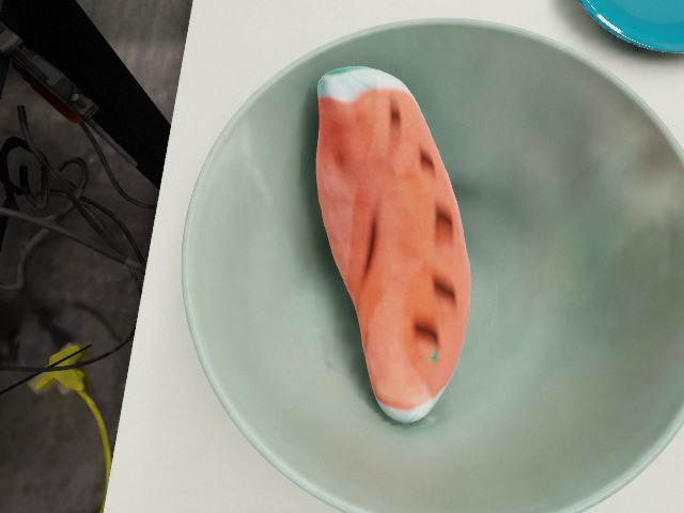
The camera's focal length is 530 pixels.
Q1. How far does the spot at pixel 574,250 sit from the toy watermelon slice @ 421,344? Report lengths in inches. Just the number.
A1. 3.0

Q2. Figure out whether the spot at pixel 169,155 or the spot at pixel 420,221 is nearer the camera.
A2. spot at pixel 420,221

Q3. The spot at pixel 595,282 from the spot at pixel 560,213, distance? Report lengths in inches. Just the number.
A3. 1.3

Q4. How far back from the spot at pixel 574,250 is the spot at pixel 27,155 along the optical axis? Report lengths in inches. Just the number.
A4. 36.4

